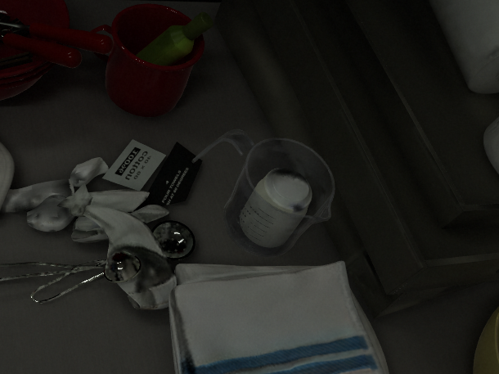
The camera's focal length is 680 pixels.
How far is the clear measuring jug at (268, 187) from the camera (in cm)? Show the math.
Real size ~ 11.1 cm
Edges: (227, 132), (302, 233)
Size in pixels = sqrt((302 - 227)**2 + (233 - 132)**2) = 126 px
Depth = focal length * real size / size in pixels = 680 * 11.1 / 126 = 59.9 cm
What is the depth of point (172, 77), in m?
0.65
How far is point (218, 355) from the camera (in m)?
0.51
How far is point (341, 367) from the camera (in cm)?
51.1
